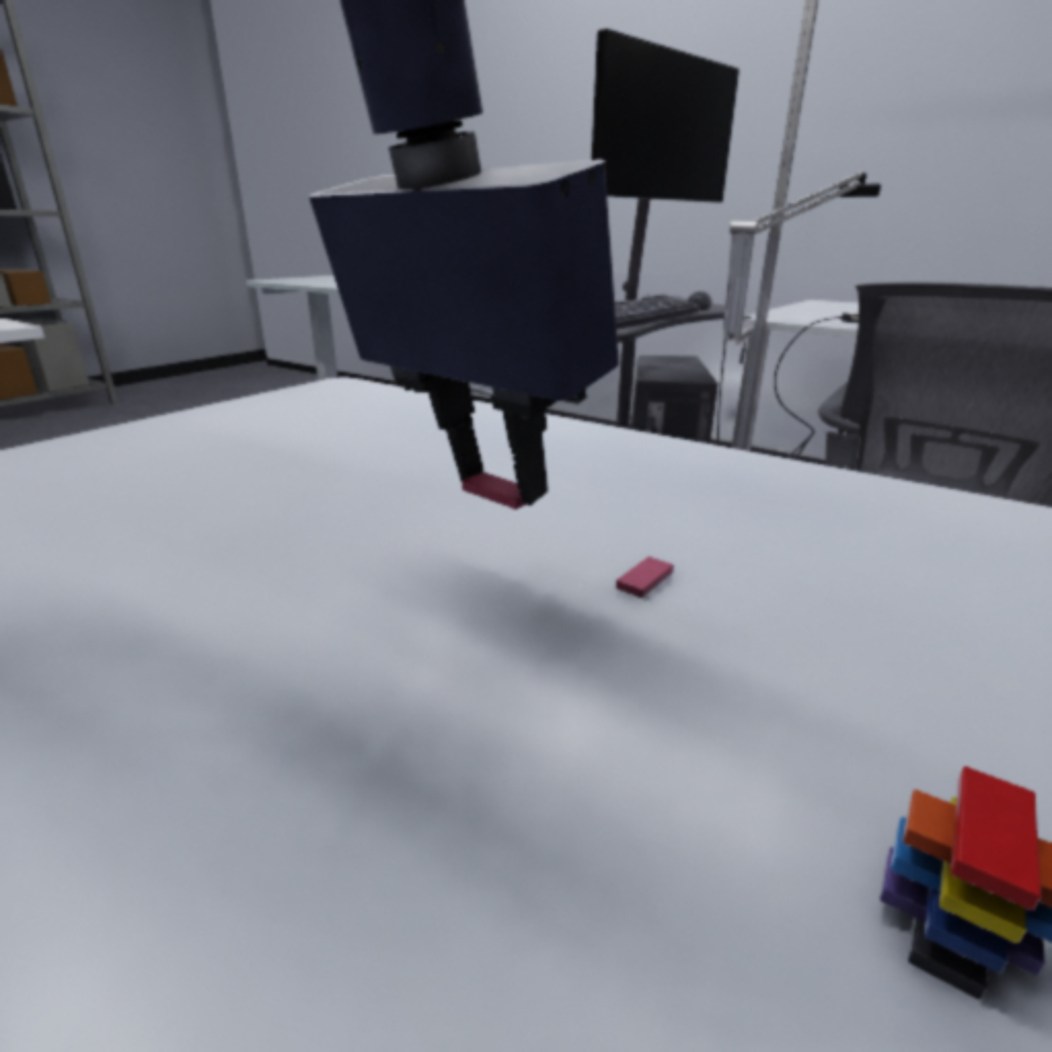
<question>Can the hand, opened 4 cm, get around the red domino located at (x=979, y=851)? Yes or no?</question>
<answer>Yes</answer>
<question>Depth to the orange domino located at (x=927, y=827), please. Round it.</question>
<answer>20 cm</answer>
